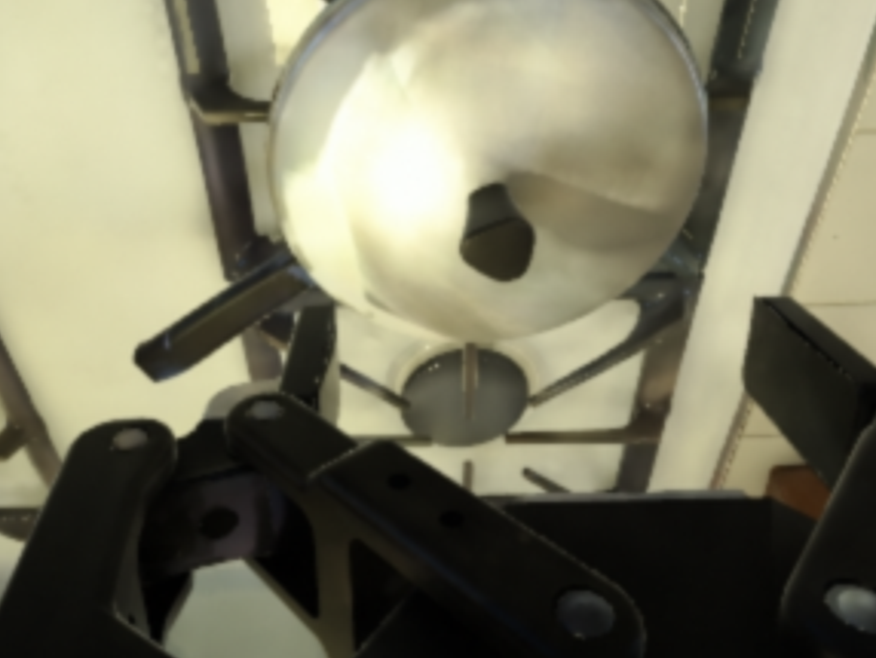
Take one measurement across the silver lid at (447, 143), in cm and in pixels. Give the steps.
True size ~ 15.4 cm
Edges: (266, 143), (706, 143)
Size in pixels = 706 - 266 = 440 px
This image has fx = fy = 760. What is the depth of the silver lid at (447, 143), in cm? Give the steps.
Depth = focal length * true size / size in pixels = 760 * 15.4 / 440 = 26.6 cm
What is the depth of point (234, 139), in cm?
36.9
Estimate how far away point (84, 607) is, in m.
0.078
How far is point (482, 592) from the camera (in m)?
0.075
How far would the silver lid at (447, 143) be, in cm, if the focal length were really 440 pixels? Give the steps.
Depth = focal length * true size / size in pixels = 440 * 15.4 / 440 = 15.4 cm
